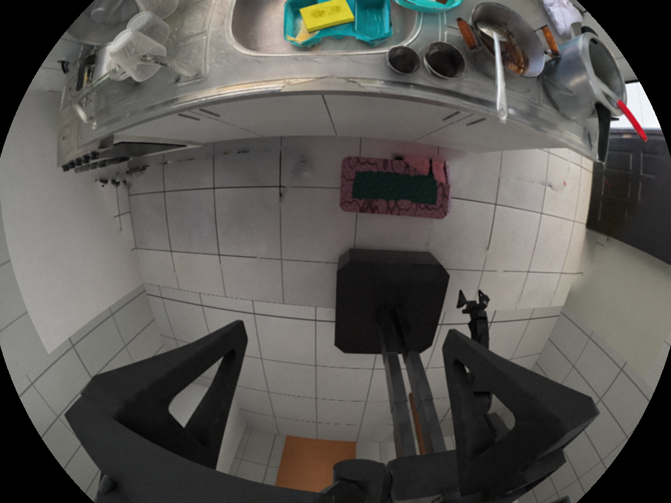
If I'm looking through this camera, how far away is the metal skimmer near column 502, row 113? About 26.6 centimetres
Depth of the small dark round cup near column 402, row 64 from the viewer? About 34.7 centimetres
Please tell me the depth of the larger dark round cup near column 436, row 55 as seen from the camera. About 33.3 centimetres
